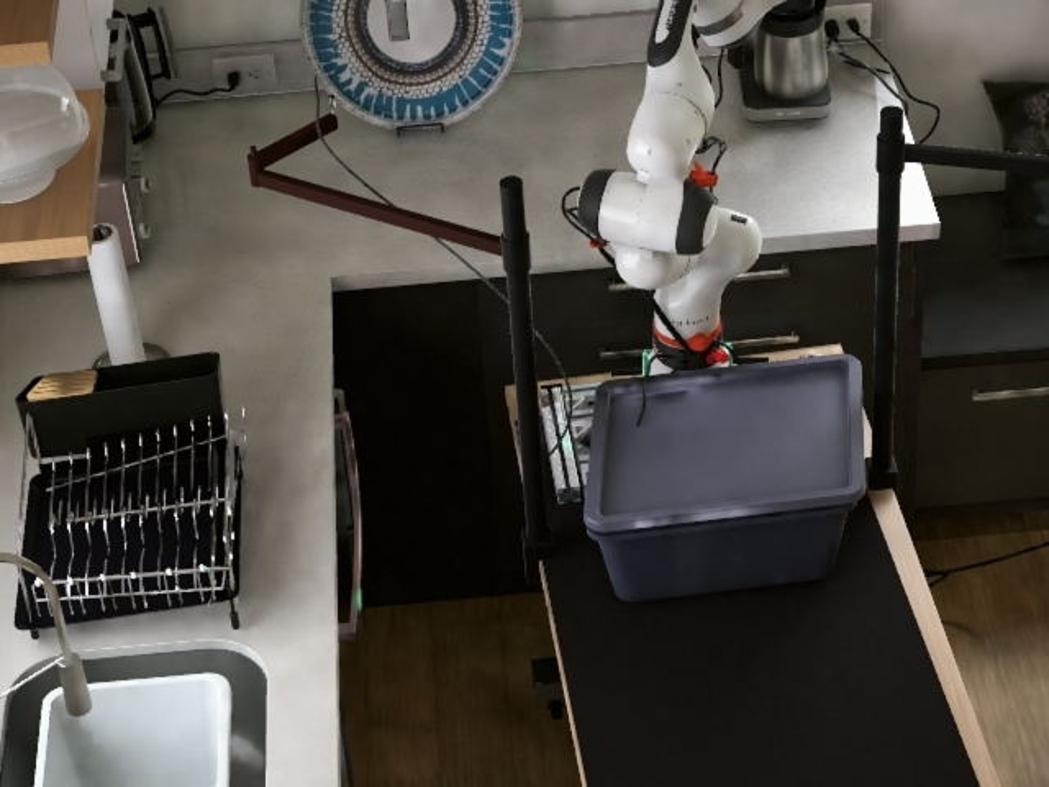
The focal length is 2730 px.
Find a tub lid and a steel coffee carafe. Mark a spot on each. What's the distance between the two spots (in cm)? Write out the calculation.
Tub lid: pixel (731, 461), depth ≈ 436.2 cm
Steel coffee carafe: pixel (802, 76), depth ≈ 520.0 cm
Offset across the image ≈ 74.1 cm
Depth offset = 520.0 - 436.2 = 83.8 cm
Straight-line distance = √(offset across the image² + depth offset²) = √(74.1² + 83.8²) = 111.9 cm
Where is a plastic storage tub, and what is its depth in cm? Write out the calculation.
Location: (653, 576)
Opposite edges: (606, 564), (839, 543)
Apparent span = √((839 - 606)² + (564 - 543)²) = 234 px
True span ≈ 37.4 cm
Distance from the camera = focal length · true span / apparent span = 2730 · 37.4 / 234 = 436.3 cm
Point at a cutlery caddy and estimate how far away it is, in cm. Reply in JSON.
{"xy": [189, 384], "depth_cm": 442.7}
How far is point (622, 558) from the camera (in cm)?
431.4
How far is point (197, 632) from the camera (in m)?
4.24
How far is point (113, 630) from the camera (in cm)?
425.0
